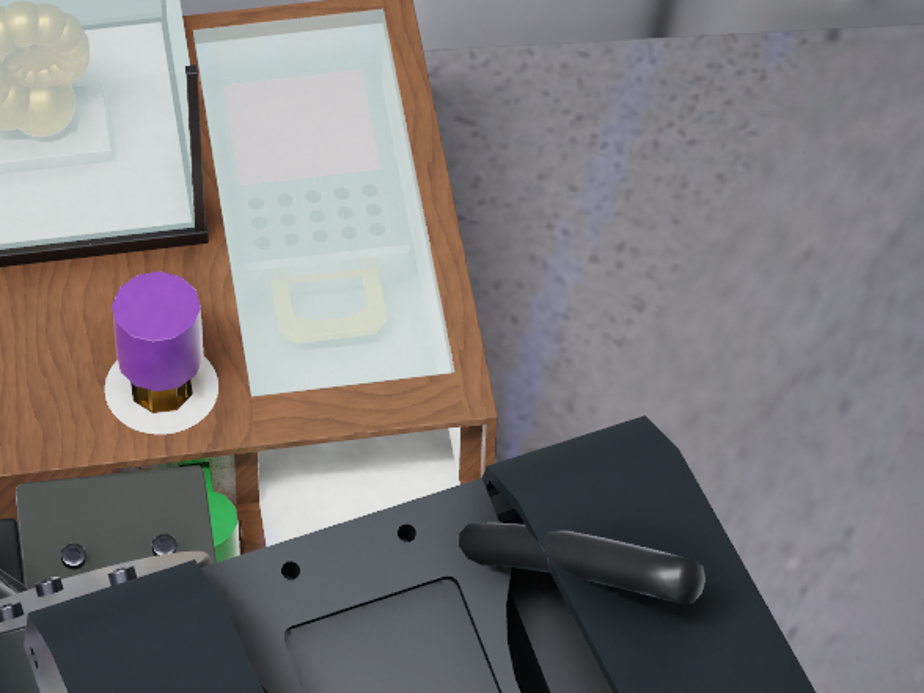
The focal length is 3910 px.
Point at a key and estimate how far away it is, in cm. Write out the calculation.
Pixel: (145, 304)
Endpoints: (114, 345), (202, 338)
Size in pixels = √((202 - 114)² + (345 - 338)²) = 88 px
Real size ≈ 2.3 cm
Distance = focal length × real size / size in pixels = 3910 × 2.3 / 88 = 102.2 cm
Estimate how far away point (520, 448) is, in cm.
111.7
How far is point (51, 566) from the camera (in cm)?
85.5
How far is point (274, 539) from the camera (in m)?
1.044
